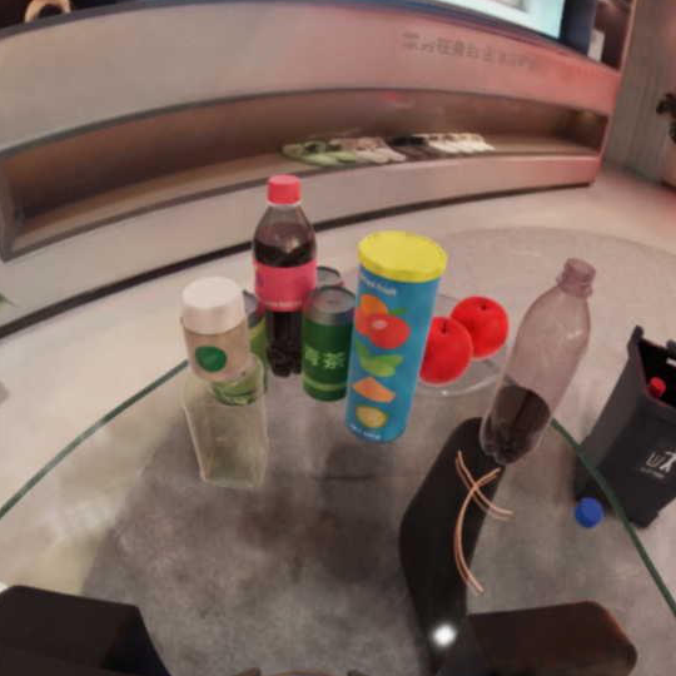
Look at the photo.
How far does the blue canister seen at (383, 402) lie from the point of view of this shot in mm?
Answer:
The z-distance from the camera to the blue canister seen at (383, 402) is 430 mm.
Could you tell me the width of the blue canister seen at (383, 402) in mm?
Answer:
From the image, the width of the blue canister seen at (383, 402) is estimated at 64 mm.
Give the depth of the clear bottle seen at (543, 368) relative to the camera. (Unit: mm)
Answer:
The clear bottle seen at (543, 368) has a depth from the camera of 354 mm.
